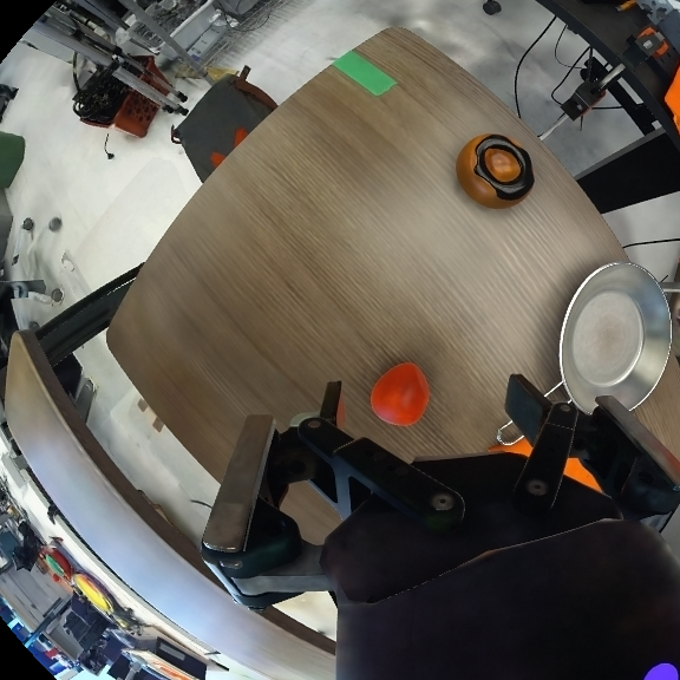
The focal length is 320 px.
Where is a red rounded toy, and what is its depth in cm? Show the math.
Position in the image: (391, 396)
Endpoints: (384, 420), (418, 369)
Apparent span = √((418 - 384)² + (420 - 369)²) = 61 px
True span ≈ 4.5 cm
Distance from the camera = focal length × true span / apparent span = 320 × 4.5 / 61 = 23.6 cm
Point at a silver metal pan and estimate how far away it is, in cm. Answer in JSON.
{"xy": [619, 319], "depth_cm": 23.0}
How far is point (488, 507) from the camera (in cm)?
7.2
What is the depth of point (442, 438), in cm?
26.1
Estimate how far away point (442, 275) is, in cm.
23.8
